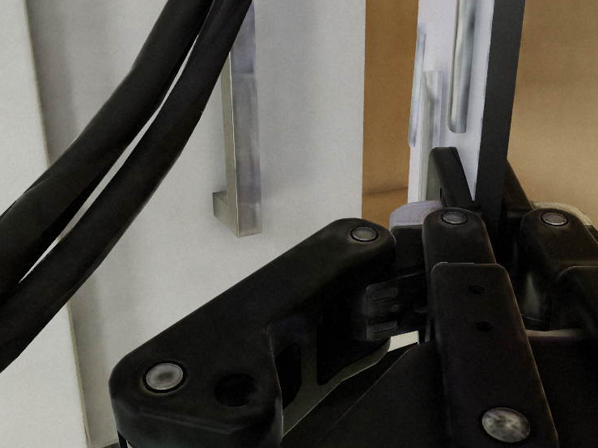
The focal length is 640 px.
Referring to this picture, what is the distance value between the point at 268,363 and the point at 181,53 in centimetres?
4.6

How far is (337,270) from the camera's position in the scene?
112mm

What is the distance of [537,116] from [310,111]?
0.220 metres

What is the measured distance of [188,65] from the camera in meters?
0.091

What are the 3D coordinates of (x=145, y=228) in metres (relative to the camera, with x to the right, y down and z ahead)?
(-0.072, 0.002, 0.307)

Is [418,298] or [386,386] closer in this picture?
[386,386]

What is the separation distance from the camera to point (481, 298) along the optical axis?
95 mm

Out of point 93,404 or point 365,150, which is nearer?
point 93,404

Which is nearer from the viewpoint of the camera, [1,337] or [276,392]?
[1,337]

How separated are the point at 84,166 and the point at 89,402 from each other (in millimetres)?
268

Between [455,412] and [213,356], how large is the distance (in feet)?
0.115

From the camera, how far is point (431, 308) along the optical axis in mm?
103

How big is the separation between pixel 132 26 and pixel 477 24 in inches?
7.14

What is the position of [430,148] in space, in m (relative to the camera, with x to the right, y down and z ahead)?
(0.040, -0.023, 0.192)

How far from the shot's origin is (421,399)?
0.289 ft

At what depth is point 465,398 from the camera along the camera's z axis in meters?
0.078

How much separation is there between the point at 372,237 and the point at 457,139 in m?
0.054

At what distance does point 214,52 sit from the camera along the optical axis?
0.091 m

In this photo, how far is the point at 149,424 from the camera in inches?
3.40

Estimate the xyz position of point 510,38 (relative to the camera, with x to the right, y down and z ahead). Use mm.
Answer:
(40, -35, 119)

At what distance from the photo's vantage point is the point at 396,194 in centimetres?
55.5

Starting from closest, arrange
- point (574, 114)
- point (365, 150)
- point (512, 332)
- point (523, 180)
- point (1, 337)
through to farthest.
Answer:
point (1, 337), point (512, 332), point (574, 114), point (523, 180), point (365, 150)

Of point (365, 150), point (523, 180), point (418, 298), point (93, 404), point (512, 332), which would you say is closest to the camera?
point (512, 332)
